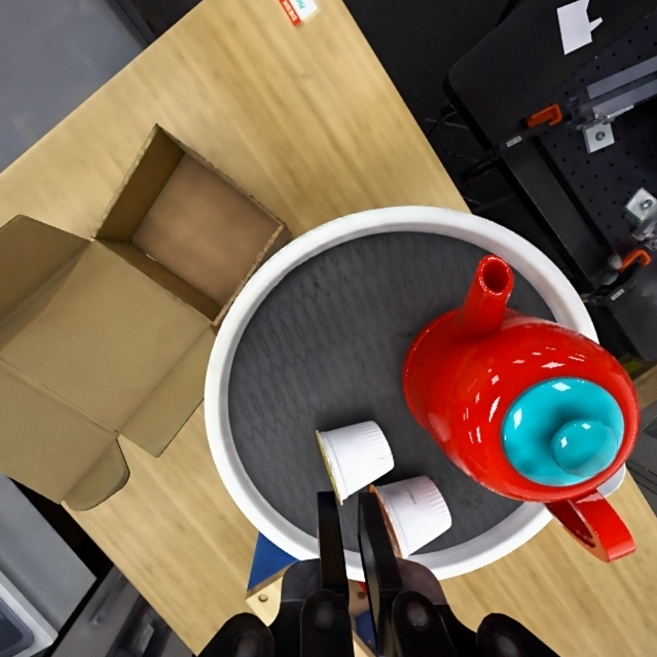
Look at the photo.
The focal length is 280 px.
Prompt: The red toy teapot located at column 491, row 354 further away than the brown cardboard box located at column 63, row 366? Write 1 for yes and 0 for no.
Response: 0

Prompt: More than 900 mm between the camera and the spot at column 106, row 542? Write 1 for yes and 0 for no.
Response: 0

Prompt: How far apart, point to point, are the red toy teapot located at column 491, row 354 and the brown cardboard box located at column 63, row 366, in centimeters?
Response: approximately 37.4 cm

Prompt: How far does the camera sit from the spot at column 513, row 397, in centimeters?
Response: approximately 14.4 cm

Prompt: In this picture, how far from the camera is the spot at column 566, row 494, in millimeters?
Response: approximately 156 mm

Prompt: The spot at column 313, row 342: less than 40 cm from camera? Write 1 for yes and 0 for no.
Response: 1

